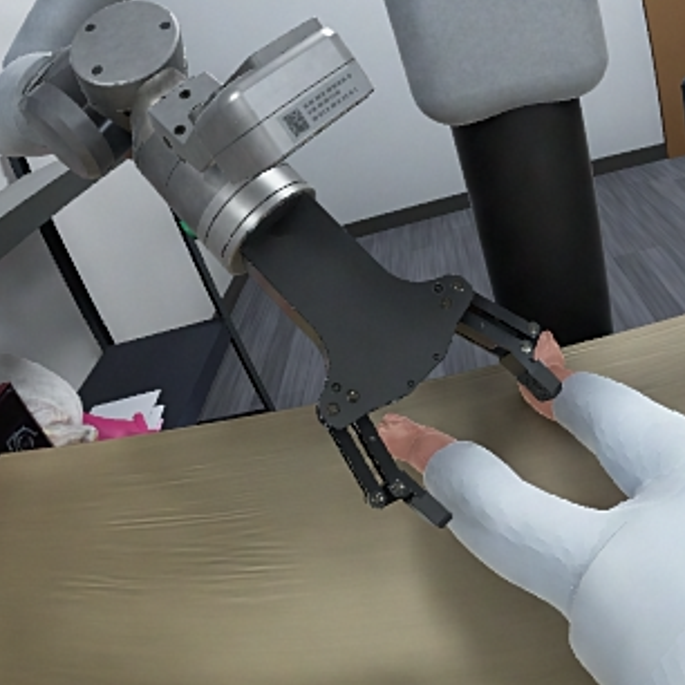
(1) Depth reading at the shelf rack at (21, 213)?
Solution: approximately 84.5 cm
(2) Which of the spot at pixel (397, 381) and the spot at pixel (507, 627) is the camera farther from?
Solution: the spot at pixel (507, 627)
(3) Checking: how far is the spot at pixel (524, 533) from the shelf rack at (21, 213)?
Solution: approximately 88.3 cm
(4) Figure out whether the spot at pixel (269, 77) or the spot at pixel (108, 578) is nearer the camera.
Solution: the spot at pixel (269, 77)
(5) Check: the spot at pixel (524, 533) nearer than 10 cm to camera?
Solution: no
